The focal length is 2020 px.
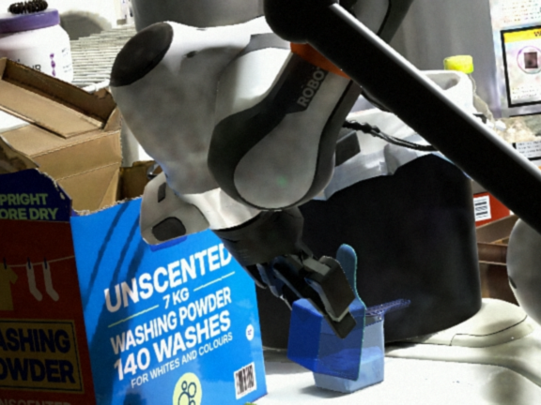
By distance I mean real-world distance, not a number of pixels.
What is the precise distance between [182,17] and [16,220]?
28.94 inches

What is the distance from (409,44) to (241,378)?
1.08 m

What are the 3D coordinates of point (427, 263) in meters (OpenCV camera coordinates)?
(0.167, 0.065, 2.147)

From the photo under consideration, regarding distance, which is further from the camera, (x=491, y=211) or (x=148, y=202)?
(x=491, y=211)

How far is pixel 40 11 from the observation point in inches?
87.52

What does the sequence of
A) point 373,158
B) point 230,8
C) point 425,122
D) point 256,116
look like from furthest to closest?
point 230,8
point 373,158
point 256,116
point 425,122

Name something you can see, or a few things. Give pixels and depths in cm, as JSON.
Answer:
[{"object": "hair tie", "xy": [13, 7], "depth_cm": 221.2}]

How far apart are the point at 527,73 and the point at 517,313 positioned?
82.7 centimetres

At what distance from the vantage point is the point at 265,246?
1754 mm

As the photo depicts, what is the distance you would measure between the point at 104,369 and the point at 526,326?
53.3 cm

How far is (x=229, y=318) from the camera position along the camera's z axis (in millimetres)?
2005

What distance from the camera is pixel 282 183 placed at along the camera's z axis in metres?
1.58

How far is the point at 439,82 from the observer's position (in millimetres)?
2212

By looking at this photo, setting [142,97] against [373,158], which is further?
[373,158]

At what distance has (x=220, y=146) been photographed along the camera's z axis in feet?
5.18

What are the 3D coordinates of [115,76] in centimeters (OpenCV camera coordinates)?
(-12.8, -10.4, 165.6)

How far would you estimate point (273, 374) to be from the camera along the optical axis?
214.4 cm

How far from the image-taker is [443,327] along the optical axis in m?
2.17
